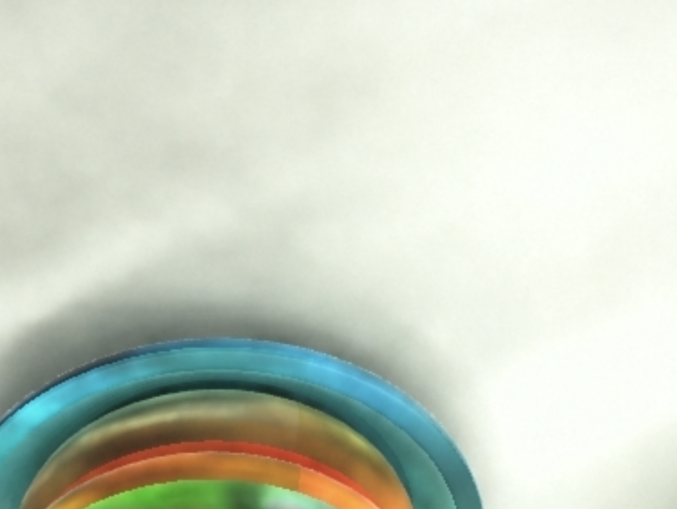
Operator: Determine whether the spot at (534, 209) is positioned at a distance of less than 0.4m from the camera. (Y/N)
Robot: Y
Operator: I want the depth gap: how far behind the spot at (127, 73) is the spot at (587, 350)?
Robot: 0.031m
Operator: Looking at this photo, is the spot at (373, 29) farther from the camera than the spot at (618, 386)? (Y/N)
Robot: N
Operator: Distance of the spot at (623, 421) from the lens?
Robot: 0.206m
